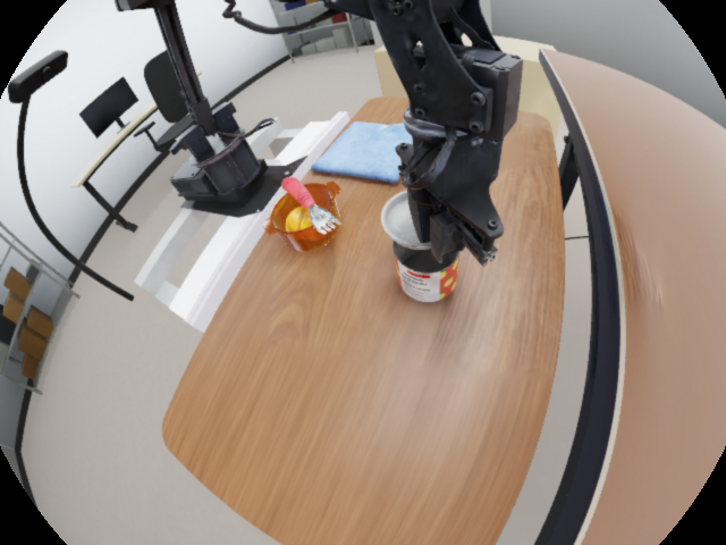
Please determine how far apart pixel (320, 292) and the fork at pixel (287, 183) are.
roughly 0.146 m
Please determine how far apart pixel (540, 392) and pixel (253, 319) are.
roughly 0.311 m
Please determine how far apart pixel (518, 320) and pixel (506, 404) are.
roughly 0.082 m
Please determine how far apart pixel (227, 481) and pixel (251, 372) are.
roughly 0.128 m
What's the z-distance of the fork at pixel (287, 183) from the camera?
roughly 0.331 m
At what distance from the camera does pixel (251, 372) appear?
roughly 0.268 m
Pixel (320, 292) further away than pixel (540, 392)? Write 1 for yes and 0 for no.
1
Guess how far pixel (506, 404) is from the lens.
roughly 0.202 m
